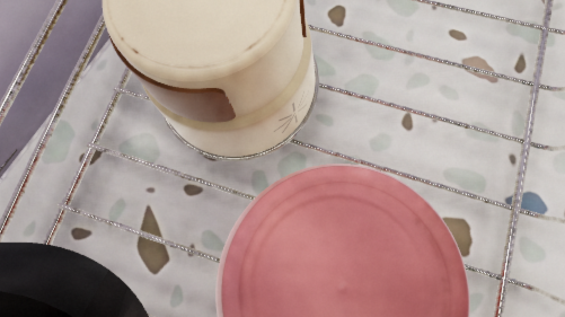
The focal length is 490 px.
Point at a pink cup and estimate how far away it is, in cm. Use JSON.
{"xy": [307, 316], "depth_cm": 10.1}
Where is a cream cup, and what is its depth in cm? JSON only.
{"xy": [238, 19], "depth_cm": 15.3}
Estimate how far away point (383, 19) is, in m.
0.28
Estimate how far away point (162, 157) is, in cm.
25.4
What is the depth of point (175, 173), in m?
0.22
